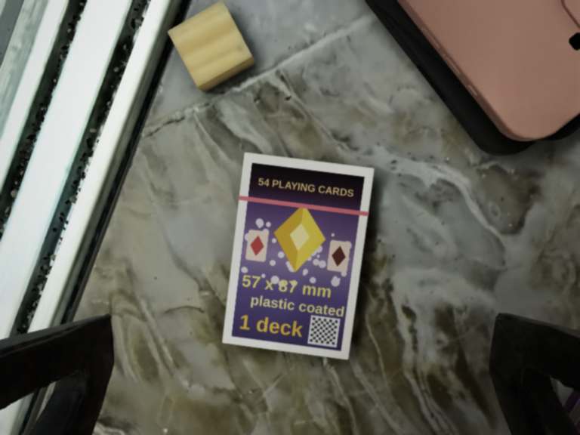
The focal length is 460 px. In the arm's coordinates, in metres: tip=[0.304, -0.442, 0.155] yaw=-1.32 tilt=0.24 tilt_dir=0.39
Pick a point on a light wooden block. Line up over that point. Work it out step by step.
Light wooden block: pixel (206, 38)
Going straight down, the gripper lands at: (303, 268)
Error right in the image: about -0.046 m
Error up in the image: about 0.107 m
Image right, in the arm's axes = (cos(yaw), sin(yaw)) = (cos(-1.32), sin(-1.32)) = (0.248, -0.969)
Image up, in the arm's axes = (-sin(yaw), cos(yaw)) = (0.969, 0.248)
Move = error right * image right + error up * image up = -0.046 * (0.248, -0.969) + 0.107 * (0.969, 0.248) = (0.092, 0.071) m
Target = tip + move = (0.304, -0.442) + (0.092, 0.071) = (0.396, -0.371) m
Length of the move = sqrt(0.092^2 + 0.071^2) = 0.116 m
Lined up to begin with (within 0.02 m)? 0.116 >= 0.02, so no
